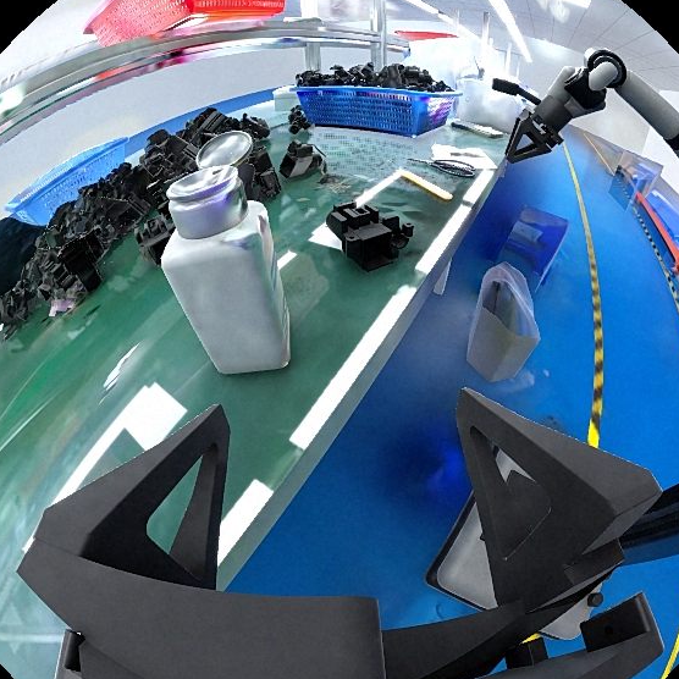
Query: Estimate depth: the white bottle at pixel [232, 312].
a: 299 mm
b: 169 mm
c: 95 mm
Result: b
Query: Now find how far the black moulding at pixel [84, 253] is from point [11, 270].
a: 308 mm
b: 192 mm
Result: a
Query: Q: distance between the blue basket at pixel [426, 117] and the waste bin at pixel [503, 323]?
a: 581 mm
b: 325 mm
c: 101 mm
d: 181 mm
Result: a
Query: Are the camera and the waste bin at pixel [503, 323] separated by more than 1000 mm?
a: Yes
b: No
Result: b
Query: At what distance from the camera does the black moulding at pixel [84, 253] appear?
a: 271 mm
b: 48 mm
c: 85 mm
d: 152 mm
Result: a
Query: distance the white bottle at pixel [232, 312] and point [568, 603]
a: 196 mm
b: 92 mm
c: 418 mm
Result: a
